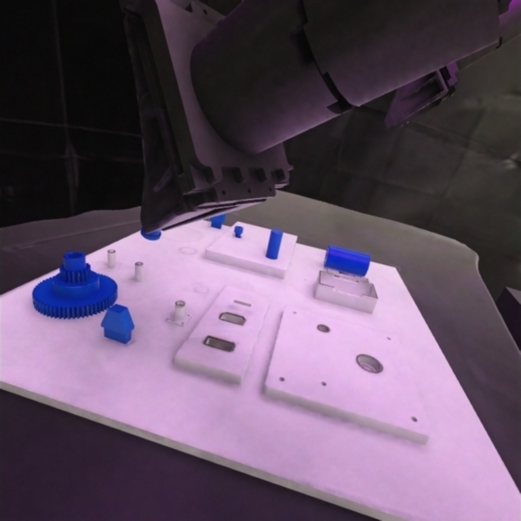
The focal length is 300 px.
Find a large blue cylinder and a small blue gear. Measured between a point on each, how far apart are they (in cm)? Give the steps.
Large blue cylinder: pixel (355, 264), depth ≈ 41.2 cm
Small blue gear: pixel (75, 262), depth ≈ 24.1 cm
Difference across the image ≈ 27.8 cm
Depth difference = 41.2 − 24.1 = 17.1 cm
Total distance = √(difference across the image² + depth difference²) = √(27.8² + 17.1²) = 32.6 cm
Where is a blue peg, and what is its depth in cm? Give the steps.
Location: (276, 241)
Edges: (271, 258), (277, 230)
Size in pixels = √((277 − 271)² + (258 − 230)²) = 29 px
Physical size ≈ 3.8 cm
Depth = focal length × physical size ÷ size in pixels = 300 × 3.8 ÷ 29 = 39.3 cm
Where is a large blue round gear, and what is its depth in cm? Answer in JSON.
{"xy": [74, 302], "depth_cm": 24.0}
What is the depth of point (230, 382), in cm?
20.8
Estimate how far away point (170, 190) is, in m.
0.181
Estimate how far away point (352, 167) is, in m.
1.406
